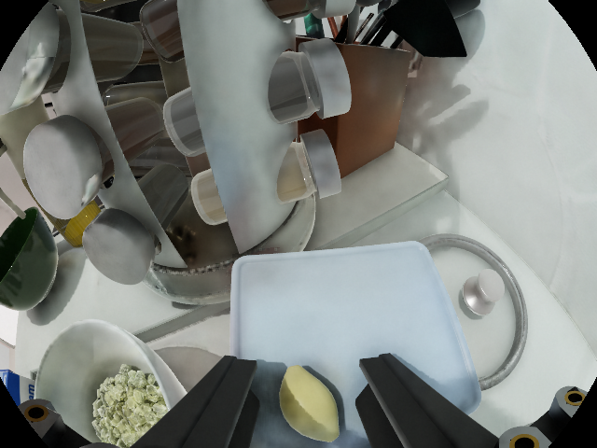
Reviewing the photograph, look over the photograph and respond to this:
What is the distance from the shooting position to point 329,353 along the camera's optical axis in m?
0.086

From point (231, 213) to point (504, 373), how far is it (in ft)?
0.795

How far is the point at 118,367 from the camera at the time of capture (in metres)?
0.115

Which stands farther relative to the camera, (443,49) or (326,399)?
(443,49)

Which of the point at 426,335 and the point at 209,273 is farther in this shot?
the point at 209,273

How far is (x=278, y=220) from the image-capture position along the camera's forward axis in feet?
0.530

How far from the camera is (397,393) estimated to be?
0.149 feet

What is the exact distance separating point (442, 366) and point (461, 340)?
0.054ft

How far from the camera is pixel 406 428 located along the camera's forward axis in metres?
0.031

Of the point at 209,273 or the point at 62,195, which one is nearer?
the point at 62,195

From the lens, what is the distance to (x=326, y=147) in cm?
13.2

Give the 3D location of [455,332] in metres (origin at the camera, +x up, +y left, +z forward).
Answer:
(-0.053, -0.076, 0.085)

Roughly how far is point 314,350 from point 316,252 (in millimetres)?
50

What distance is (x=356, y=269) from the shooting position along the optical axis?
11.4 cm

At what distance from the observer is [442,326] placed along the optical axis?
0.089 meters

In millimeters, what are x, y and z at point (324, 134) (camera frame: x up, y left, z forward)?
(55, -16, 136)

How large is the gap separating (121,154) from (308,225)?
143mm

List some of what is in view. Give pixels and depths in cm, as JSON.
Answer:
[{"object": "garlic clove", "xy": [319, 408], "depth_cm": 6.1}, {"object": "spice jar", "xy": [55, 181], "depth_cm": 5.8}, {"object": "black scraper", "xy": [419, 29], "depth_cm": 14.7}]
